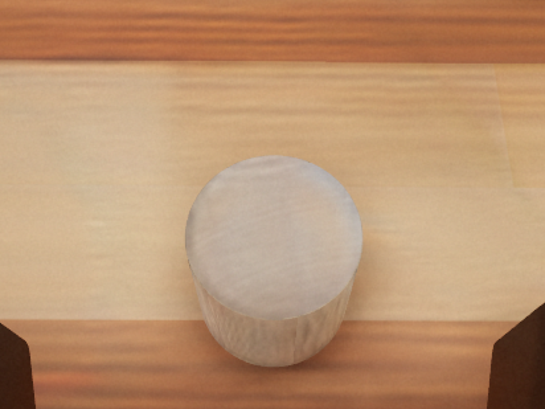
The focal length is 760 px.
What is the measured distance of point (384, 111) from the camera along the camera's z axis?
164 mm

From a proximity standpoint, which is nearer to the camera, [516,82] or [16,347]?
[16,347]

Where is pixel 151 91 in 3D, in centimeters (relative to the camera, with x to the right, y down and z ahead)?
(-2.7, -2.5, 16.6)

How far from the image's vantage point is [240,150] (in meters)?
0.160

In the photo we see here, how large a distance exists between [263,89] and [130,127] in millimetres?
30

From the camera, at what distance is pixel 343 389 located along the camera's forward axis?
0.139m

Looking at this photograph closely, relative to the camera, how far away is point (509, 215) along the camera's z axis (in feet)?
0.505

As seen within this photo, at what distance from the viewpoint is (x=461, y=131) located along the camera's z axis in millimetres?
162

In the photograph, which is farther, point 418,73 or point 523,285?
point 418,73

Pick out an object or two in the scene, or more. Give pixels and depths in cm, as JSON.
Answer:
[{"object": "cylinder", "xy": [251, 227], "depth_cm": 12.0}]

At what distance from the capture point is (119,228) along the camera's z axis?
0.153 m

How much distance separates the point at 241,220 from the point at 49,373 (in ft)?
0.163

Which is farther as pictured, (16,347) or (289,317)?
(289,317)

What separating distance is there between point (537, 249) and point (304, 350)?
53 millimetres

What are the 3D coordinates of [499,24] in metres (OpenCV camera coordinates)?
(0.053, -0.042, 0.175)

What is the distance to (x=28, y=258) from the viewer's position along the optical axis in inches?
5.90

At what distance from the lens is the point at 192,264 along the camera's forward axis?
117 millimetres

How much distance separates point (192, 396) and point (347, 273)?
1.64 inches
